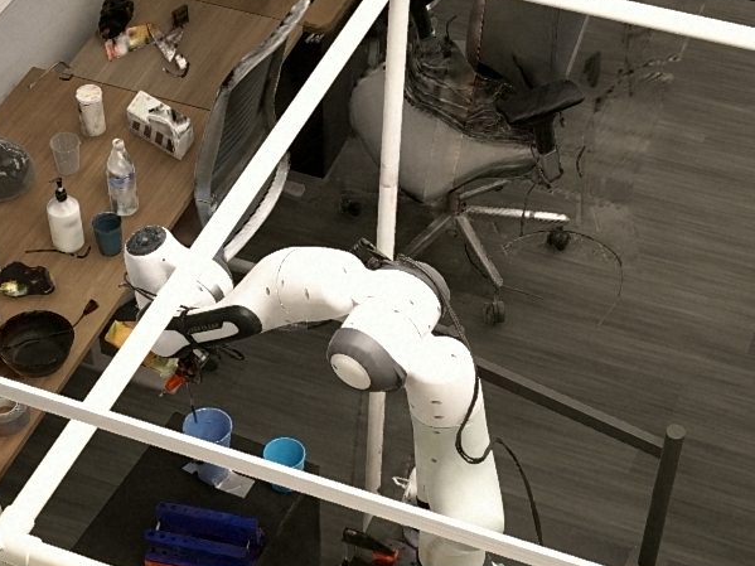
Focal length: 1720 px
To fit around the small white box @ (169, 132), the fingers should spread 0.1 m.
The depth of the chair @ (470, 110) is 4.7 m.
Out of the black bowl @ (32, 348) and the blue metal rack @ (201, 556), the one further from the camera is the black bowl.
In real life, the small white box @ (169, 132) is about 0.2 m long.
